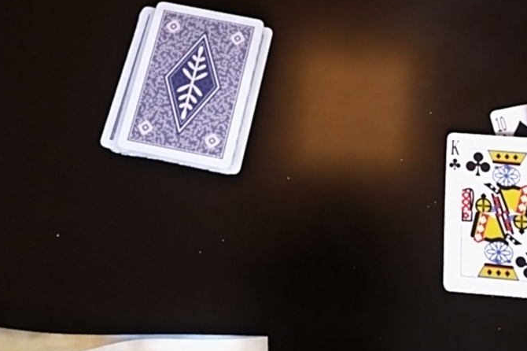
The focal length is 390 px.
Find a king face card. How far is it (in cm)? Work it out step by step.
Location: (500, 203)
Endpoints: (502, 295), (506, 136)
Span in the image = sqrt((506 - 502)**2 + (295 - 136)**2) = 159 px
Actual span ~ 8.8 cm
Distance from the camera = focal length * actual span / span in the image = 390 * 8.8 / 159 = 21.6 cm
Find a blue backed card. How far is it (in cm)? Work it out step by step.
Location: (167, 120)
Endpoints: (172, 158), (208, 10)
Span in the image = sqrt((208 - 172)**2 + (158 - 10)**2) = 152 px
Actual span ~ 8.8 cm
Distance from the camera = focal length * actual span / span in the image = 390 * 8.8 / 152 = 22.6 cm
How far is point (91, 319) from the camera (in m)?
0.21
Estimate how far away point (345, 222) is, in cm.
22.0
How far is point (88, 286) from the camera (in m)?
0.21
